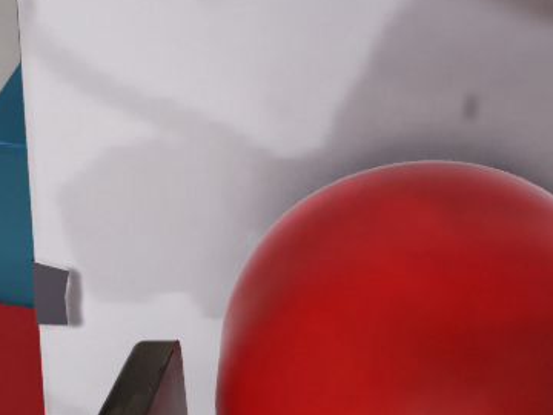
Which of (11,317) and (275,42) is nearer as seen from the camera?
(275,42)

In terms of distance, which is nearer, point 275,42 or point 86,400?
point 275,42

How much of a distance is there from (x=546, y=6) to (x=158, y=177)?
7.4cm

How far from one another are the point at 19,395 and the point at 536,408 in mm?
410

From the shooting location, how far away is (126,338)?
0.194 m

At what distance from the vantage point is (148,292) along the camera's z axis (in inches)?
7.29

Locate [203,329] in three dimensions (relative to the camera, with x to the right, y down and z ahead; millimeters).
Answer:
(-15, 25, 190)

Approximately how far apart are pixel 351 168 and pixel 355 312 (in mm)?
42

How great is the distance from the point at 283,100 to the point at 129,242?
44 mm

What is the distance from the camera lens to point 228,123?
159 mm

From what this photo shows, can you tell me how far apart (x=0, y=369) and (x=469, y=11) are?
412 millimetres

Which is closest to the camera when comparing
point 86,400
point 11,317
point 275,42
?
point 275,42

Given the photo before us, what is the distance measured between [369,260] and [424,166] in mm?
24

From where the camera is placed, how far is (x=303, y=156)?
16.1cm

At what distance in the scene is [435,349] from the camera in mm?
119

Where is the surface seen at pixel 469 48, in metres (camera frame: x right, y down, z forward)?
(0.031, -0.026, 0.145)

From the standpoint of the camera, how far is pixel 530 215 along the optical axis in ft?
0.437

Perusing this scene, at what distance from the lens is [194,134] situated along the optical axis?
16.1cm

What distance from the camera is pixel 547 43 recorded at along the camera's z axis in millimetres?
143

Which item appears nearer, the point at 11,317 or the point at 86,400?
the point at 86,400

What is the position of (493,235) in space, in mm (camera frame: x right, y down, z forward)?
(31, 4, 127)

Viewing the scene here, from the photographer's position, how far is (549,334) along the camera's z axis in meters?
0.120

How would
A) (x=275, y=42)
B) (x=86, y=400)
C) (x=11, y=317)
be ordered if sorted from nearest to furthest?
(x=275, y=42), (x=86, y=400), (x=11, y=317)
